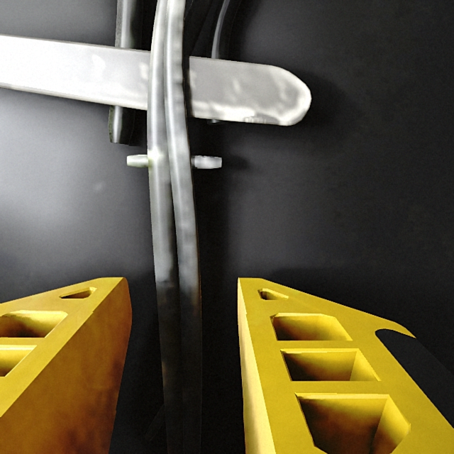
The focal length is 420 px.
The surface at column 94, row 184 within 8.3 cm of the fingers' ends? Yes
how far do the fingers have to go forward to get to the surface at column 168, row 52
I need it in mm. That'd be 19 mm.
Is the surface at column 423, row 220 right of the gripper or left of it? My answer: right.
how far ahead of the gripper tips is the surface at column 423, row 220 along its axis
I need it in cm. I'd say 1.7 cm.
